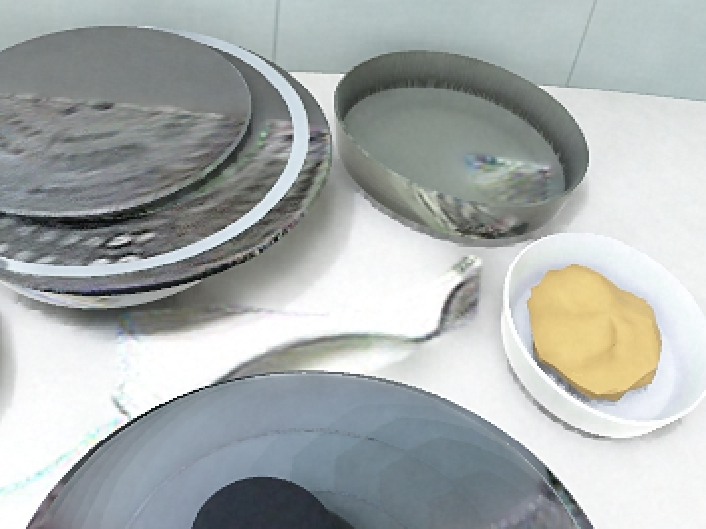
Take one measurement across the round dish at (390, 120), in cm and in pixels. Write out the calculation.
True size ≈ 19.9 cm
Edges: (334, 103), (578, 185)
Size in pixels = √((578 - 334)² + (185 - 103)²) = 257 px
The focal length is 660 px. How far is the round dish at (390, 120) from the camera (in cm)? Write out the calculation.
Depth = focal length × true size / size in pixels = 660 × 19.9 / 257 = 51.1 cm
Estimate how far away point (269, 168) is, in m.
0.386
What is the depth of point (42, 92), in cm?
41.6
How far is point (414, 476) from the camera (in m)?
0.224
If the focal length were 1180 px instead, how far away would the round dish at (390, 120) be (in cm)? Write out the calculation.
Depth = focal length × true size / size in pixels = 1180 × 19.9 / 257 = 91.4 cm
